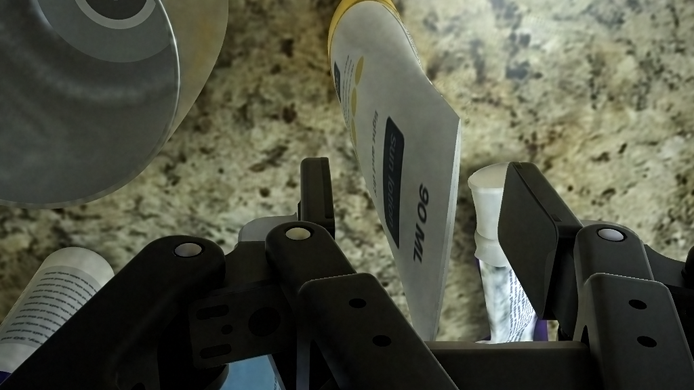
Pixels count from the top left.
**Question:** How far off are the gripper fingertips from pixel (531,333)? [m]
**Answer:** Roughly 0.191 m

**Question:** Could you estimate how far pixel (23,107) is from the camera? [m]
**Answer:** Roughly 0.230 m

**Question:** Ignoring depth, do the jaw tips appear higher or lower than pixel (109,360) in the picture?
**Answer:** Higher

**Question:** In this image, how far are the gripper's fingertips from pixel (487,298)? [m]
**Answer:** Roughly 0.143 m

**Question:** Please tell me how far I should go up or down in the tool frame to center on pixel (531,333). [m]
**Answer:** Down 0.131 m

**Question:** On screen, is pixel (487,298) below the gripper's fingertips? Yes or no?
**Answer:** Yes

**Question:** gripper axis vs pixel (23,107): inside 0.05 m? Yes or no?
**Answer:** No

